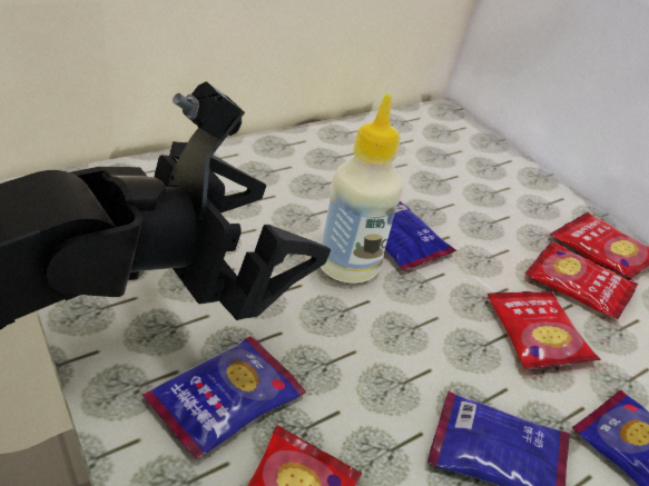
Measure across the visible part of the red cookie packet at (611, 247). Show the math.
Physical size ≈ 9.4 cm
Edge pixels: (566, 223), (647, 267)
Size in the image = √((647 − 566)² + (267 − 223)²) = 92 px
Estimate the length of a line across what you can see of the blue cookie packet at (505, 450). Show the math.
Physical size ≈ 9.6 cm
Edge pixels: (437, 427), (566, 471)
Size in the image = √((566 − 437)² + (471 − 427)²) = 136 px
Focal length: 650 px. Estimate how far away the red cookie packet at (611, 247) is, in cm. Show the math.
Distance = focal length × physical size ÷ size in the image = 650 × 9.4 ÷ 92 = 66.4 cm
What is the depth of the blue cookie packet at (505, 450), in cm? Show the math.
Distance = focal length × physical size ÷ size in the image = 650 × 9.6 ÷ 136 = 45.9 cm
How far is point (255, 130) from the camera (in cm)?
80.3
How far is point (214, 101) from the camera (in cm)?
40.8
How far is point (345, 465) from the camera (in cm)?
44.4
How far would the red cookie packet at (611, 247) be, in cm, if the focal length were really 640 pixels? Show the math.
Distance = focal length × physical size ÷ size in the image = 640 × 9.4 ÷ 92 = 65.4 cm
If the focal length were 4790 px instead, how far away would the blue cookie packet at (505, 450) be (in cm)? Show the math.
Distance = focal length × physical size ÷ size in the image = 4790 × 9.6 ÷ 136 = 338.1 cm
